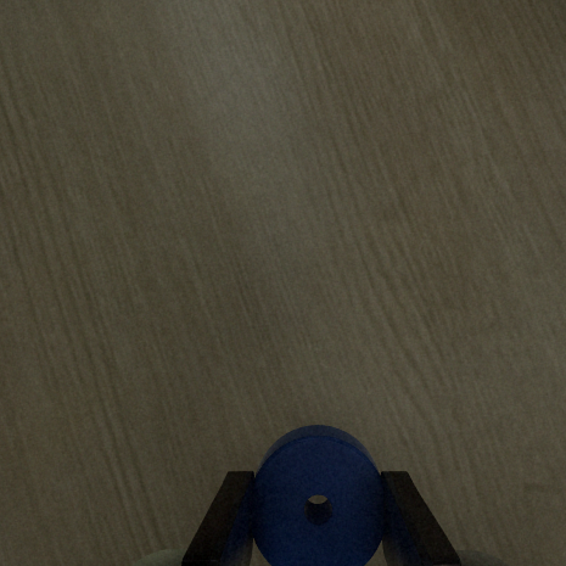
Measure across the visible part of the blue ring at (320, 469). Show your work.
Real span ≈ 3.5 cm
Opposite edges: (250, 505), (383, 505)
Span in pixels = 383 - 250 = 133 px
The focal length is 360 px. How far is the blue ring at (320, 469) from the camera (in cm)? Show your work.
Depth = focal length × real span / span in pixels = 360 × 3.5 / 133 = 9.5 cm
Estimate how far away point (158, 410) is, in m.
0.15
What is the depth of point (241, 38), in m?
0.17
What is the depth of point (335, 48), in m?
0.17
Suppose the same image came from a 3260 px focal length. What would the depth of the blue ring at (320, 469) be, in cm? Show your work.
Depth = focal length × real span / span in pixels = 3260 × 3.5 / 133 = 85.8 cm
